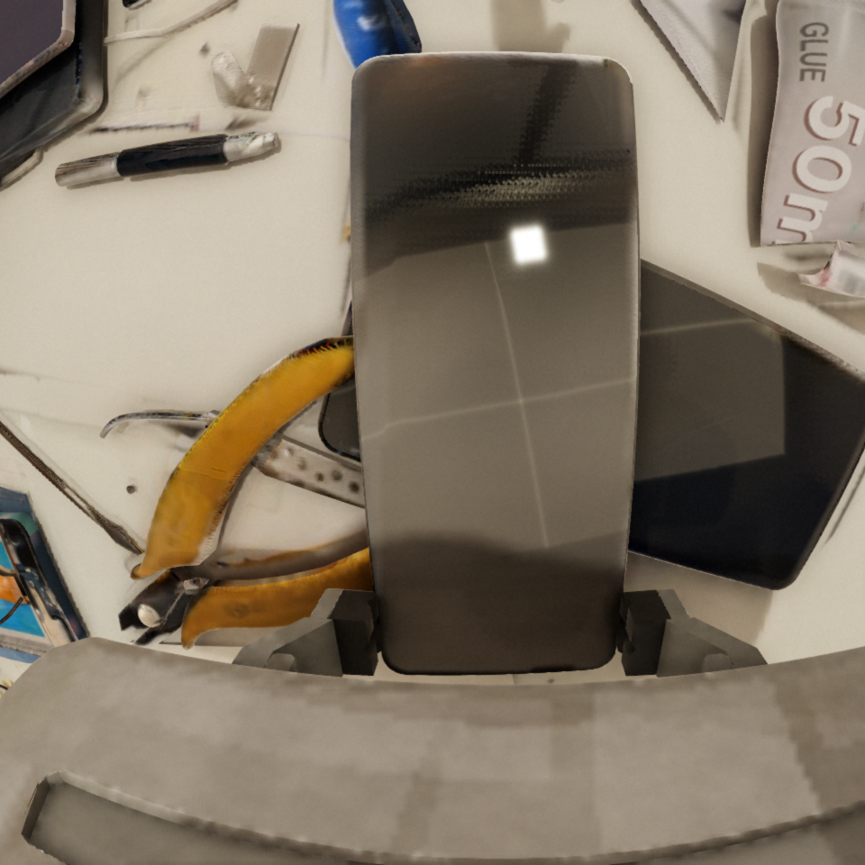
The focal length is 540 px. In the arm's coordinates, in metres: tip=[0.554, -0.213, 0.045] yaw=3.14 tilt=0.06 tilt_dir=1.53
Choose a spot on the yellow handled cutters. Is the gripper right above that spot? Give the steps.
Yellow handled cutters: pixel (177, 514)
Where the gripper would land: (499, 571)
Offset right in the picture ≈ -0.098 m
Offset up in the picture ≈ 0.023 m
Picture right, in the arm's axes = (cos(yaw), sin(yaw)) = (cos(3.14), sin(3.14)) = (-1.000, 0.002)
Picture up, in the arm's axes = (-sin(yaw), cos(yaw)) = (-0.002, -1.000)
Move = offset right * picture right + offset up * picture up = -0.098 * (-1.000, 0.002) + 0.023 * (-0.002, -1.000) = (0.098, -0.023) m
Goal = tip + move = (0.554, -0.213) + (0.098, -0.023) = (0.652, -0.236) m
Length of the move = sqrt(0.098^2 + (-0.023)^2) = 0.101 m
Lined up (within 0.02 m)? 0.101 >= 0.02, so no
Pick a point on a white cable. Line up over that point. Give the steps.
White cable: pixel (188, 22)
Where the gripper would land: (499, 571)
Offset right in the picture ≈ -0.092 m
Offset up in the picture ≈ 0.174 m
Picture right, in the arm's axes = (cos(yaw), sin(yaw)) = (cos(3.14), sin(3.14)) = (-1.000, 0.002)
Picture up, in the arm's axes = (-sin(yaw), cos(yaw)) = (-0.002, -1.000)
Move = offset right * picture right + offset up * picture up = -0.092 * (-1.000, 0.002) + 0.174 * (-0.002, -1.000) = (0.092, -0.174) m
Goal = tip + move = (0.554, -0.213) + (0.092, -0.174) = (0.646, -0.387) m
Length of the move = sqrt(0.092^2 + (-0.174)^2) = 0.197 m
Lined up before the move (within 0.02 m)? 0.197 >= 0.02, so no
